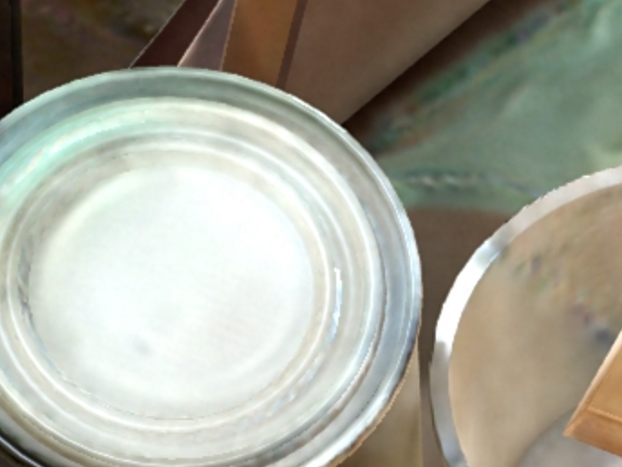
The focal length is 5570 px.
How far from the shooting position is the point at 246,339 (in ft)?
3.683

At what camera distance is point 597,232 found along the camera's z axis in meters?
1.195

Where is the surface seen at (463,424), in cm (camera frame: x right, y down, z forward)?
(3.2, 4.1, 118.4)

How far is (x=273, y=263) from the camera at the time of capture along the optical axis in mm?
1131

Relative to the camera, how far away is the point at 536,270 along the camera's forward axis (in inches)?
46.95

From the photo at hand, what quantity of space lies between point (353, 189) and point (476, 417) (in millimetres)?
81

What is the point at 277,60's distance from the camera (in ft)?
3.969

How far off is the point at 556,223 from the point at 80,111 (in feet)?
0.357

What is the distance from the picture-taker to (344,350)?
112.1cm

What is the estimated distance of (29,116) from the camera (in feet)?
3.753

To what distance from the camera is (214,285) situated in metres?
1.128

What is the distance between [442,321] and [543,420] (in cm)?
7.9

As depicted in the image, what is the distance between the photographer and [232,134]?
114.5cm

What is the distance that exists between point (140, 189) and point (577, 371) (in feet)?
0.457

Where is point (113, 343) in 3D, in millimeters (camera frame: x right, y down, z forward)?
(-40, 22, 1122)

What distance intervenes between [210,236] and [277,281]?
0.017 m

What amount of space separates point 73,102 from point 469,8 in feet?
0.557

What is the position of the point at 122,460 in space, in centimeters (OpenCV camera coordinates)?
(-3.7, 4.5, 110.5)
